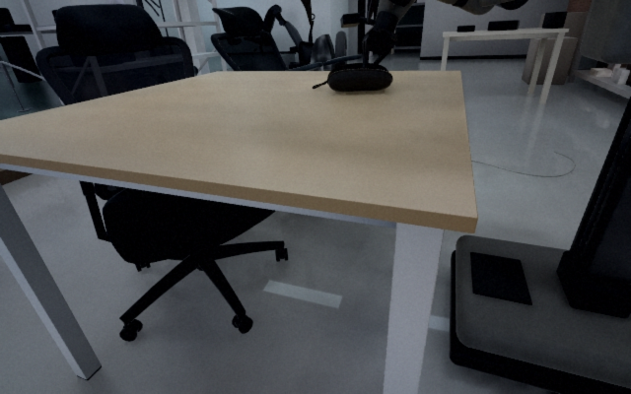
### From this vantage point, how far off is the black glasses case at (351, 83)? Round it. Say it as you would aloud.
Eighty-two centimetres.

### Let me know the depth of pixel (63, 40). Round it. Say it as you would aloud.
One hundred twelve centimetres.

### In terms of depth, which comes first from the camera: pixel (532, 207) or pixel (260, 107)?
Pixel (260, 107).

